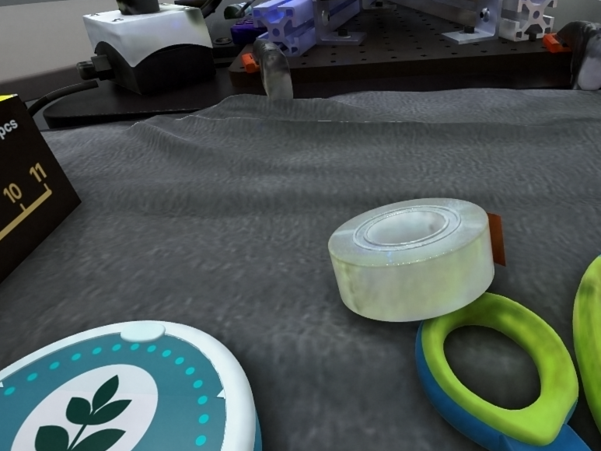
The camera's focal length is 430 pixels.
<question>will need to grip the tape roll, how wide is it
A rough figure will do. Tell me briefly.</question>
<answer>About 2 in across.</answer>
<question>depth of the tape roll
A rough figure will do. Tell me briefly.</question>
<answer>5 in or so.</answer>
